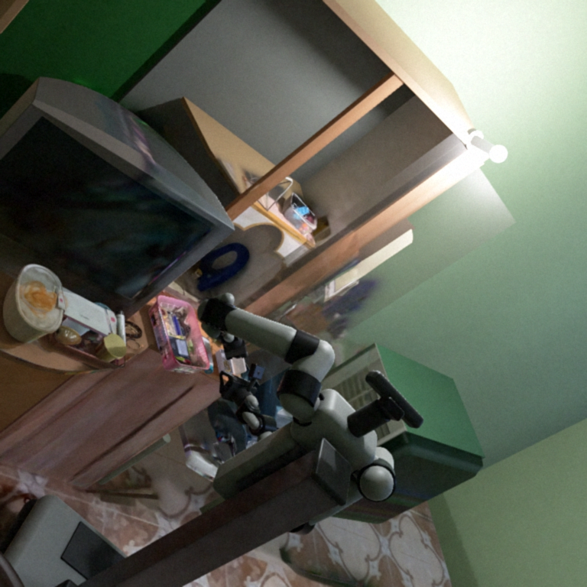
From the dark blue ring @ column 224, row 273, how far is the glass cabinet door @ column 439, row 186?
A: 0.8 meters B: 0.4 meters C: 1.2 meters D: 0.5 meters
A
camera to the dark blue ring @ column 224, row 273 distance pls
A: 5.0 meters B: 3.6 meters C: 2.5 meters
C
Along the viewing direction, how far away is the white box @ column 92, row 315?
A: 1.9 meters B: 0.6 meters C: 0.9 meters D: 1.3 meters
A
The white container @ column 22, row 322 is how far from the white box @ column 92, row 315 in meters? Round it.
0.2 meters
